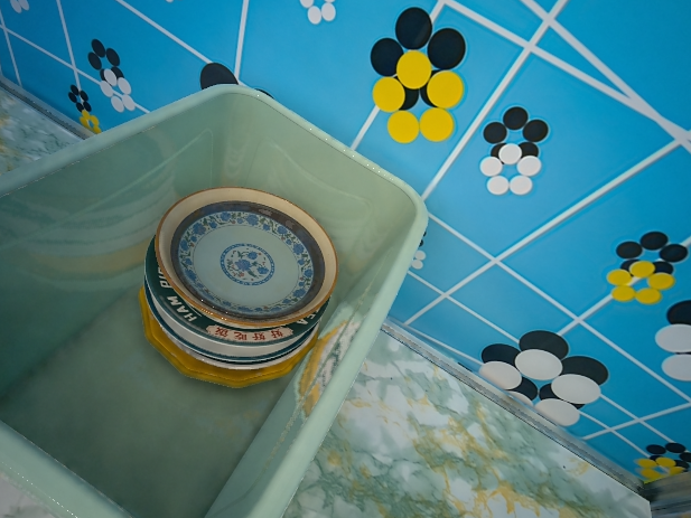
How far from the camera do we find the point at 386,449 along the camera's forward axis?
16.95 inches

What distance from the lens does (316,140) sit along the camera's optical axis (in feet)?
1.36

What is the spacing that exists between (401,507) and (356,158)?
1.168 feet

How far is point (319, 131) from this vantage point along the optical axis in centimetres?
41.0

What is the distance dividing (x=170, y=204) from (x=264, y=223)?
0.10m

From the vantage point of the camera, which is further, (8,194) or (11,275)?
(11,275)

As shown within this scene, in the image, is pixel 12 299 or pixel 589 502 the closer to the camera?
pixel 12 299

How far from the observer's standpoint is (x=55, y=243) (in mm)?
299

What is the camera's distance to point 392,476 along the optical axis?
0.41 m

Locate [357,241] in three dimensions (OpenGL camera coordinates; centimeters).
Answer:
(1.4, 2.1, -46.5)

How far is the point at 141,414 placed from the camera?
36.4cm

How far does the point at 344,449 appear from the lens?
1.357 ft

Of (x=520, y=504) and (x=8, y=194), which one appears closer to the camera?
(x=8, y=194)

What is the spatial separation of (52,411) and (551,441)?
56.0cm

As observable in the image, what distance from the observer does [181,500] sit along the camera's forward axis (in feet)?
1.10

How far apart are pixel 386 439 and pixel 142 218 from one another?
34.3 centimetres

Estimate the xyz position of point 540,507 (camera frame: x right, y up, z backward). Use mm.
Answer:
(222, -284, -455)

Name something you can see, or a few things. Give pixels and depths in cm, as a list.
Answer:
- beige plate (174, 216): 38.4 cm
- blue grey plate (233, 253): 40.3 cm
